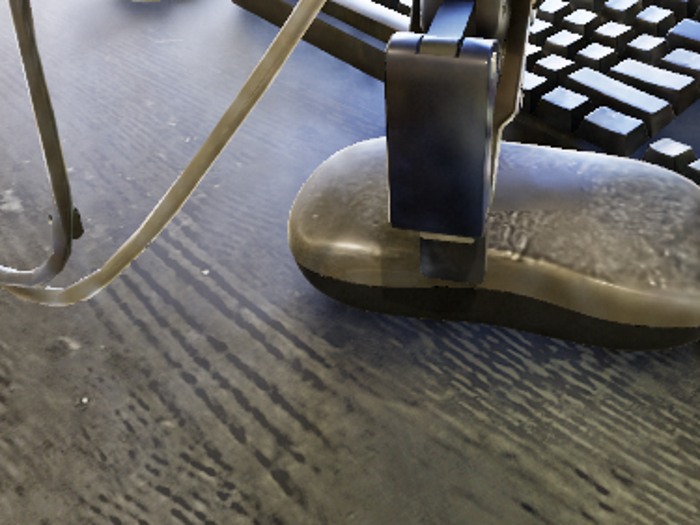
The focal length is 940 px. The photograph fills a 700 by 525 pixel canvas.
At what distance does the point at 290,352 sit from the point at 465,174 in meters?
0.140

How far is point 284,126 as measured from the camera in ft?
1.591

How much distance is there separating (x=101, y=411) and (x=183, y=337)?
4.5 centimetres

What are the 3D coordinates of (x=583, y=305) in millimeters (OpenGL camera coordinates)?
(84, -15, -338)

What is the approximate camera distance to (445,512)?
30.9 cm

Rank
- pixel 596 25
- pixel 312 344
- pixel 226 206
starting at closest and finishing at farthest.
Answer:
1. pixel 312 344
2. pixel 226 206
3. pixel 596 25

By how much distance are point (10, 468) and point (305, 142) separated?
21.5 cm

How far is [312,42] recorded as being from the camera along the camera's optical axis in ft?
1.766

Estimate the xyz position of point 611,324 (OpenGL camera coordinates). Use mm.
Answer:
(95, -22, -339)

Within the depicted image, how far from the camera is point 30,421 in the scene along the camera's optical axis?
13.77 inches

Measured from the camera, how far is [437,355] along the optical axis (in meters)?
0.360

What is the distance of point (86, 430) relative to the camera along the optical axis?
13.57 inches

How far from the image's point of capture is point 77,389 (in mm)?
360

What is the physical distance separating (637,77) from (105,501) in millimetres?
294

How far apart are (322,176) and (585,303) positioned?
115 millimetres

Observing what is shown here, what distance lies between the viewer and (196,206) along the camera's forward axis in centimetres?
44.0

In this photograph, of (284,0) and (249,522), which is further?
(284,0)

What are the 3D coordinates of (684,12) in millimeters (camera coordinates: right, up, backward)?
(166, 125, -466)

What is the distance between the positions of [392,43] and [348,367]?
0.507 ft

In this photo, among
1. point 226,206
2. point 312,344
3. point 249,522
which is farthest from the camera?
point 226,206

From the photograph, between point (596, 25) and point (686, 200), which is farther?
point (596, 25)

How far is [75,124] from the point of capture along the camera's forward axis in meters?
0.500
